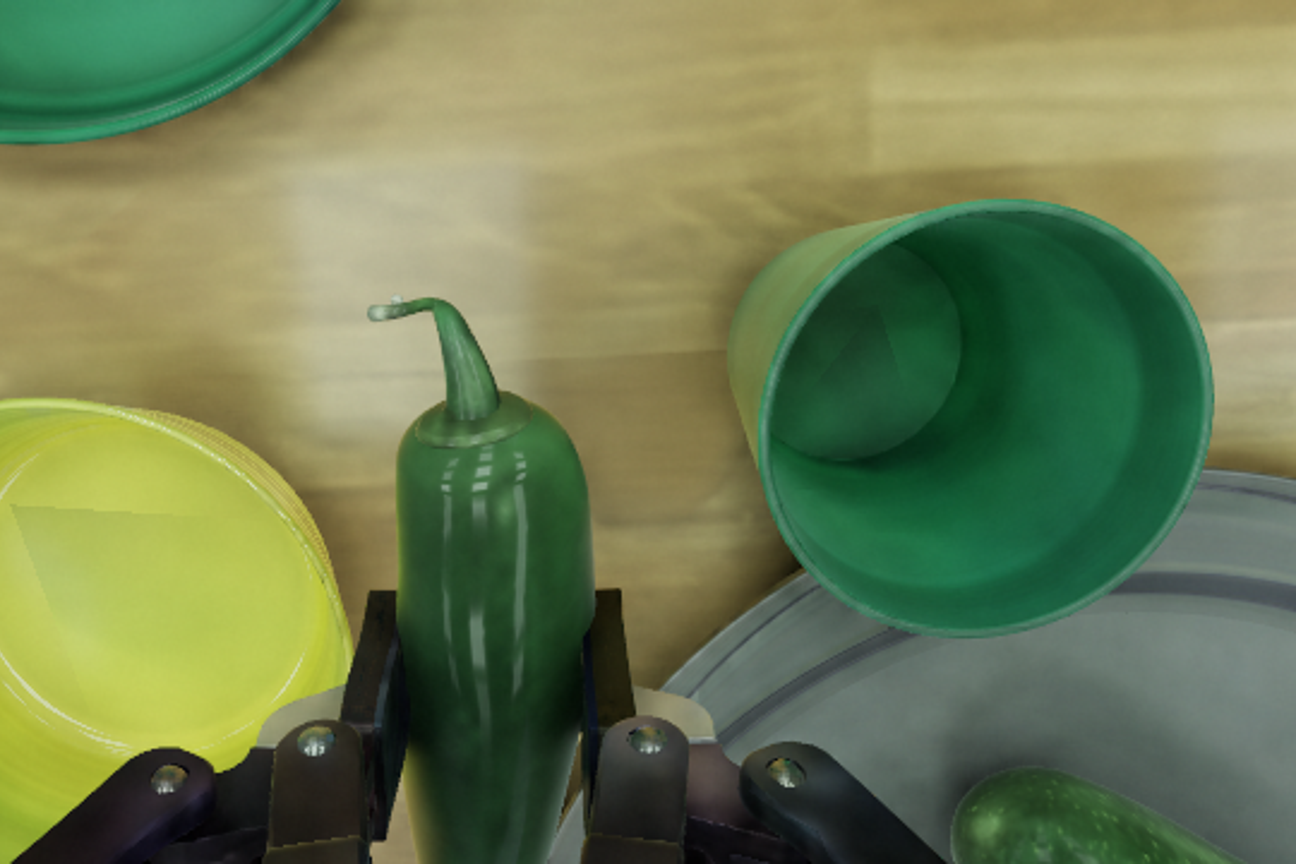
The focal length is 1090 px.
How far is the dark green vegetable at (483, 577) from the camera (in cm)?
17.2
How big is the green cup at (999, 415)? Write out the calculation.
Real size: about 7.5 cm
Endpoints: (756, 466), (1211, 371)
Apparent size = sqrt((1211 - 756)^2 + (466 - 371)^2) = 465 px
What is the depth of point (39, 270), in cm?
25.8
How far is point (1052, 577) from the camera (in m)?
0.19
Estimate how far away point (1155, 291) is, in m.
0.17
